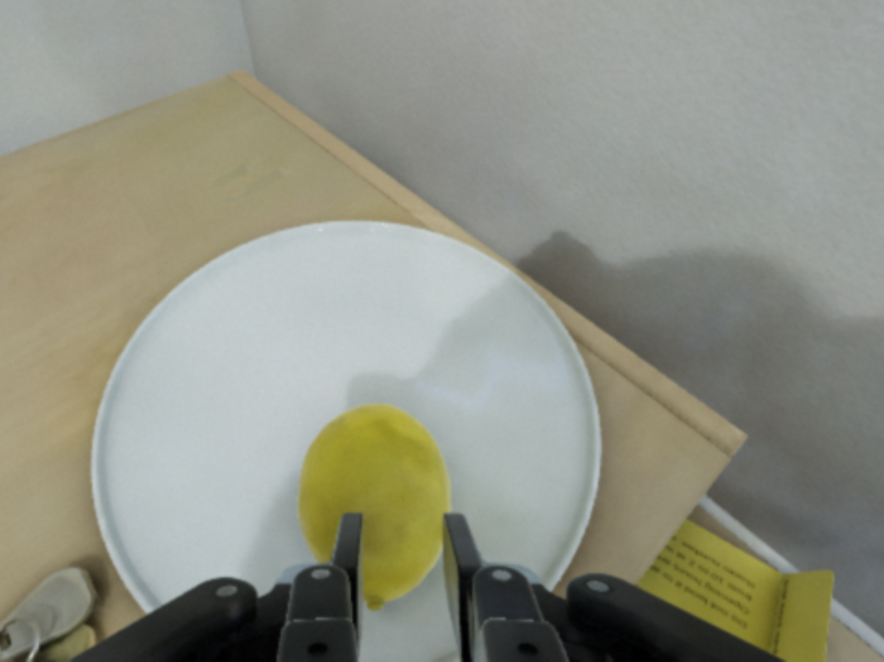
Determine how far the end effector tips are from the point at 870,353.
Answer:
Distance is 324 millimeters.
what correction lines the end effector up with the point at 600,67? horizontal and vertical
Answer:
I'd say 142 millimeters to the right and 247 millimeters up.
What's the distance between the gripper's fingertips and the point at 499,89?
Answer:
370 millimeters.
What's the along-axis gap between the gripper tips and the point at 600,67?
Answer:
Approximately 165 millimeters.
